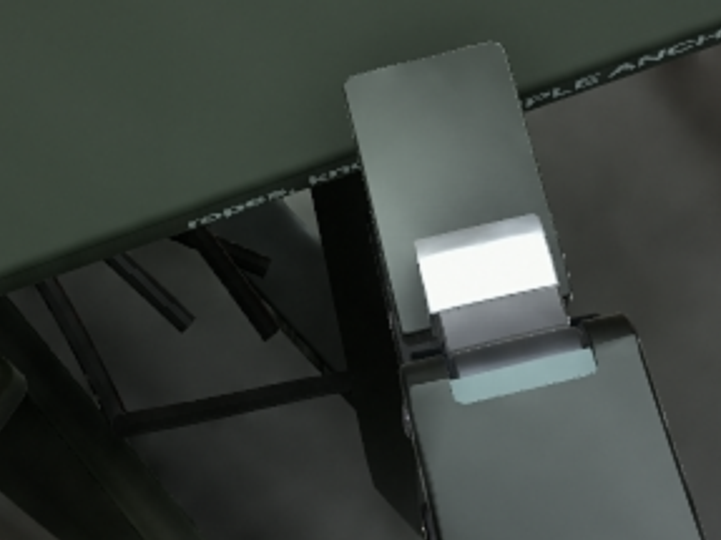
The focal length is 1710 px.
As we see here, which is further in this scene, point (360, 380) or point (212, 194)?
point (360, 380)

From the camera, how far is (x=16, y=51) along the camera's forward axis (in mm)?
263

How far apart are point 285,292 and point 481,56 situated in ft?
2.388

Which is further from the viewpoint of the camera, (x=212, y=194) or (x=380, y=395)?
(x=380, y=395)

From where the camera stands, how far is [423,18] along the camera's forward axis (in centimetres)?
26.2

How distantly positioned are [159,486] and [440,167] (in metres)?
1.034

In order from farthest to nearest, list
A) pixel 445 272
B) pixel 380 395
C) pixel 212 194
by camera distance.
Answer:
pixel 380 395
pixel 212 194
pixel 445 272

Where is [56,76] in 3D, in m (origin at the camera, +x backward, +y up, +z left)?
(-0.262, 0.030, 0.047)

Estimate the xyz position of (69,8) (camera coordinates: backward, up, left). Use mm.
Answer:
(-265, 41, 46)

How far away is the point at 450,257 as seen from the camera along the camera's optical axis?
210mm

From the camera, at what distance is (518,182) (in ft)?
0.734

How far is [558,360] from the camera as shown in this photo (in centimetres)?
19.2

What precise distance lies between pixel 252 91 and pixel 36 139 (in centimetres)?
3.4

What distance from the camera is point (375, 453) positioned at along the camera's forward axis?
1035 millimetres

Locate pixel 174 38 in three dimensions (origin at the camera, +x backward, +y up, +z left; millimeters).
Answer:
(-263, 36, 29)

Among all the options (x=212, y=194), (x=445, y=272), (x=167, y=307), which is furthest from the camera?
(x=167, y=307)

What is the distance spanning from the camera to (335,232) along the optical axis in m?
0.608

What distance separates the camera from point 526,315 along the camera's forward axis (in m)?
0.206

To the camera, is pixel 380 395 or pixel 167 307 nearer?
pixel 167 307

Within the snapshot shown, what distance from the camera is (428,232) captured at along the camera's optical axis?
8.76 inches

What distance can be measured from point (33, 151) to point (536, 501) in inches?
4.36

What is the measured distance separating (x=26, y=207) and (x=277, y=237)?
0.707 m

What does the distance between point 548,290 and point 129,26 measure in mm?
91
